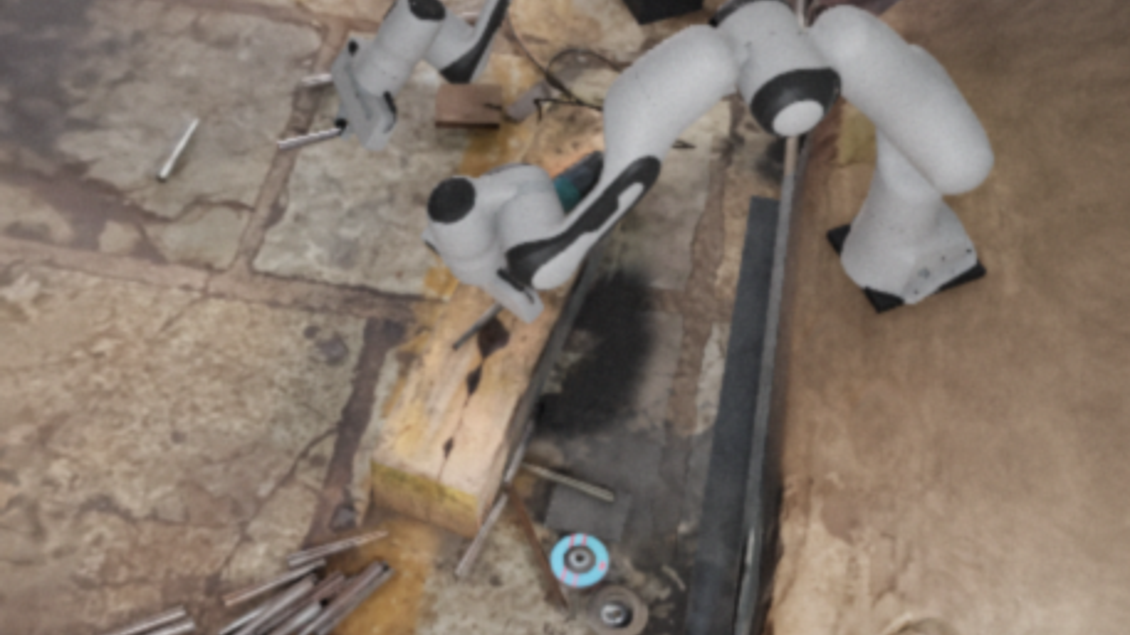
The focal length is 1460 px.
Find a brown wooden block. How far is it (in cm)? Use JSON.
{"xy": [473, 105], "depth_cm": 268.0}
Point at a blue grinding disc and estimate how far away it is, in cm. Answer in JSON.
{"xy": [589, 576], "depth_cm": 211.9}
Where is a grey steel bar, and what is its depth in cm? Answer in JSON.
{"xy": [735, 408], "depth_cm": 232.1}
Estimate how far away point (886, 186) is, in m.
2.180
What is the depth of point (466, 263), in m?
2.012
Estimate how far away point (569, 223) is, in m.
1.908
